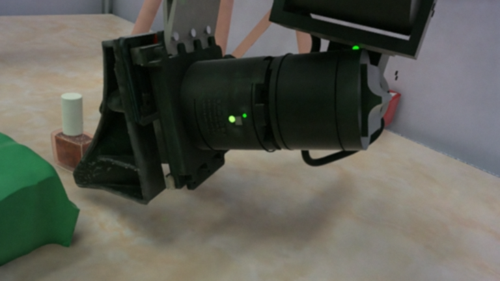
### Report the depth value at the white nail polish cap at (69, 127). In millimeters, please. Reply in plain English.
About 328 mm.

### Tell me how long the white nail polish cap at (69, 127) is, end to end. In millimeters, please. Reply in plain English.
My estimate is 34 mm.

